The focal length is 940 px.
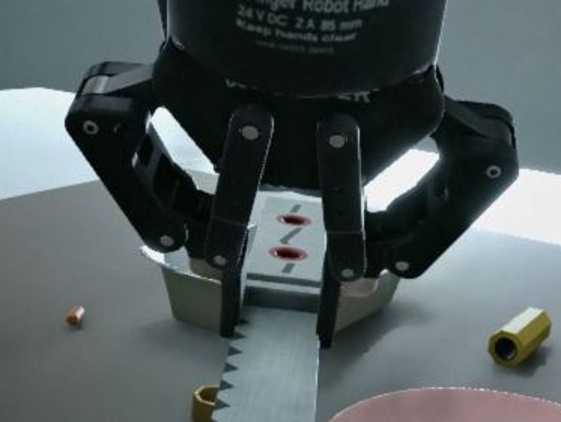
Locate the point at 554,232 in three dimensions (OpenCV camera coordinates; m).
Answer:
(0.325, 0.026, 1.104)

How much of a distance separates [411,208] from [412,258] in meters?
0.02

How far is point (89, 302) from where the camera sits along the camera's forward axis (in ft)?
2.39

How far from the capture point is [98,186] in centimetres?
110.7

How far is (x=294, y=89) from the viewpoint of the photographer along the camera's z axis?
23.3 centimetres

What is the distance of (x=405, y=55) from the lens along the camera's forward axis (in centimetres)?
23.6

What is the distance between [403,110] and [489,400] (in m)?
0.33

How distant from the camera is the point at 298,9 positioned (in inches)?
8.58

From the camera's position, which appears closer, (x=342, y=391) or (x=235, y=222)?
(x=235, y=222)

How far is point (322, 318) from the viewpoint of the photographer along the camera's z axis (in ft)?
1.07

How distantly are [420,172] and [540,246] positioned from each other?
39.6 centimetres

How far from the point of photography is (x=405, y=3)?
22.4 centimetres

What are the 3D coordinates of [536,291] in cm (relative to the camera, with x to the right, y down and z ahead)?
(23.6, 7.4, 86.0)

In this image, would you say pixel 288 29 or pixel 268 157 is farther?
pixel 268 157

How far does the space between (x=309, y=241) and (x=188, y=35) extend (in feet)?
0.56

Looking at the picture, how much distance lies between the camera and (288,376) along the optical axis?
0.991 ft
